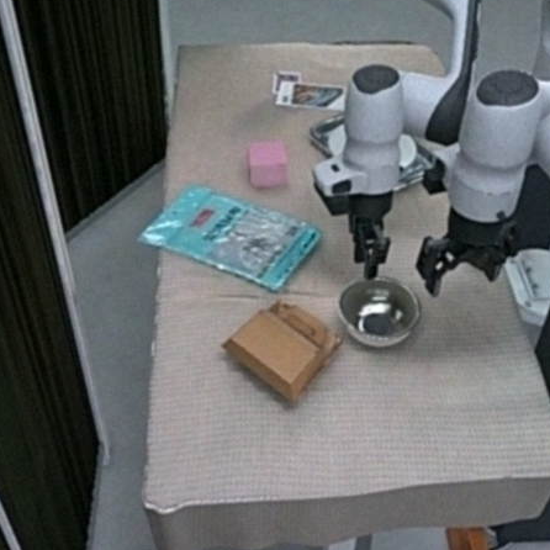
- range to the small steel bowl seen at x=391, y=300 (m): 1.40
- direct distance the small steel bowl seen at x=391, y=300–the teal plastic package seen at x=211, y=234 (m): 0.35
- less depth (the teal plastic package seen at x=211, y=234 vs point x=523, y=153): point x=523, y=153
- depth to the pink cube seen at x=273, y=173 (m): 1.60
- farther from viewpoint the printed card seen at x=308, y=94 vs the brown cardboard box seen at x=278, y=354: printed card
